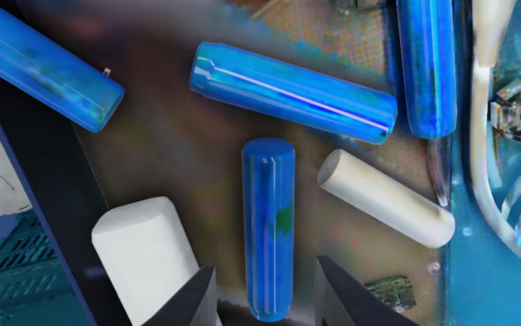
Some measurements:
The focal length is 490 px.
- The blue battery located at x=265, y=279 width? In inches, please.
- Around 0.6 inches
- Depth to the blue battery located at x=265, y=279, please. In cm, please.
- Around 14.1 centimetres
